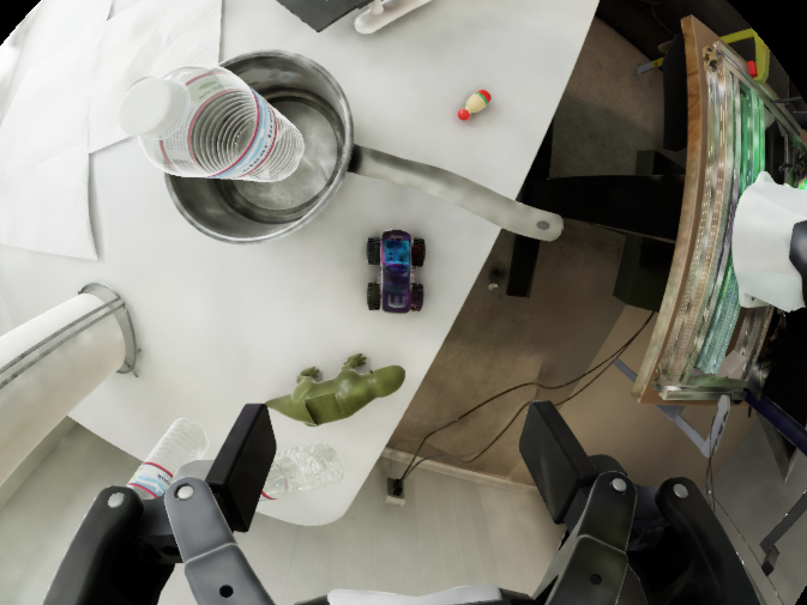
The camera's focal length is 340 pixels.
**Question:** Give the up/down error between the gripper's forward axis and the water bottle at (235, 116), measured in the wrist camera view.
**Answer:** I'd say 11.3 centimetres up.

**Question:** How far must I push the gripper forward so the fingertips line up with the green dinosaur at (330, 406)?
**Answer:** 16.7 centimetres forward.

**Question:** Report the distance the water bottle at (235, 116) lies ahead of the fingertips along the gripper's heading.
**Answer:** That'd be 5.5 centimetres.

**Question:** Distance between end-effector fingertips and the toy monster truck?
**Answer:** The toy monster truck is 17.3 centimetres away.

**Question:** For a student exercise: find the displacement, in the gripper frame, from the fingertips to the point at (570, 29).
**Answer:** Should be 18.9 centimetres to the right, 28.2 centimetres up and 22.1 centimetres forward.

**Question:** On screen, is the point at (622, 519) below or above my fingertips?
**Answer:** The point at (622, 519) appears below the fingertips in the frame.

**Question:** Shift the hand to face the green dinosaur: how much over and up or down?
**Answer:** It needs 5.8 centimetres to the left and 12.3 centimetres down.

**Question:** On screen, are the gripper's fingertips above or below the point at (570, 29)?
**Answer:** The gripper's fingertips appear below the point at (570, 29) in the picture.

